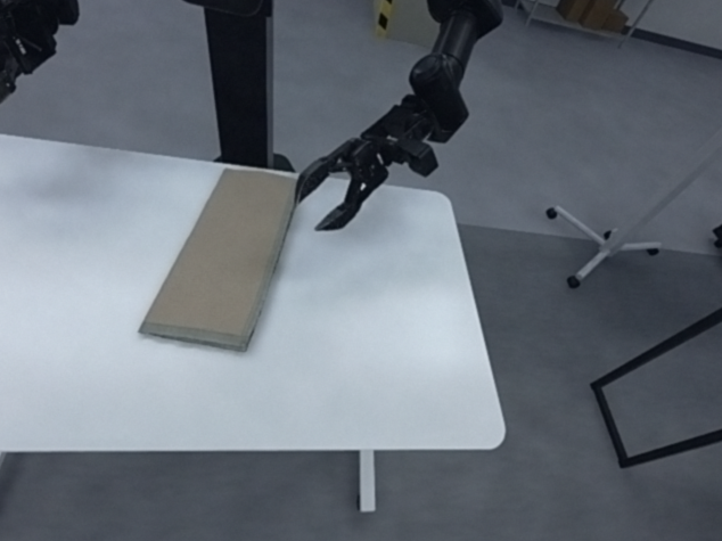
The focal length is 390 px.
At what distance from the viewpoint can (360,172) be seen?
66.7cm

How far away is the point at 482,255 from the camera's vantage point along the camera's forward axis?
6.519 feet

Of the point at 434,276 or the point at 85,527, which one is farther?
the point at 85,527

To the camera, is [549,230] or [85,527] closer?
[85,527]

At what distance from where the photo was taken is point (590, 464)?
1.431m

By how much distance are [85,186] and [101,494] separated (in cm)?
89.4

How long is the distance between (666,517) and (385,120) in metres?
1.703

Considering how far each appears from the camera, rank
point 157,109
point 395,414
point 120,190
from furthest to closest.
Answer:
point 157,109
point 120,190
point 395,414

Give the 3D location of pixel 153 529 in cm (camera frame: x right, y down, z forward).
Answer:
(-57.4, 71.7, 110.6)

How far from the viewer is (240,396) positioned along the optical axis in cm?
58.5

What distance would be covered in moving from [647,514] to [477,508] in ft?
2.143

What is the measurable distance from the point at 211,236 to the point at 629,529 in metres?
1.651

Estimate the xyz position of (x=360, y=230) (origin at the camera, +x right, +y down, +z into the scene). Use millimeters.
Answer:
(0, -85, 838)

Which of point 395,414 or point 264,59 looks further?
point 264,59

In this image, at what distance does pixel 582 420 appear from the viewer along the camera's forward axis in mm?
1532

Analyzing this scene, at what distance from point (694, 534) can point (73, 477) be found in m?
2.048

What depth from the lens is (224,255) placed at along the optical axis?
0.713m

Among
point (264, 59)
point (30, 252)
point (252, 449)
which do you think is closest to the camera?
point (252, 449)

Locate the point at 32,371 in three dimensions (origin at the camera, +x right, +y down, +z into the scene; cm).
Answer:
(-45.3, 14.0, 56.0)

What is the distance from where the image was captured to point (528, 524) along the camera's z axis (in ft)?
4.174

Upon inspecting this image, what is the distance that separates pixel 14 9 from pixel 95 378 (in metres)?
0.628

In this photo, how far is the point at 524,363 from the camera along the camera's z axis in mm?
1643

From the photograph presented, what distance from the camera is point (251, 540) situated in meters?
1.126
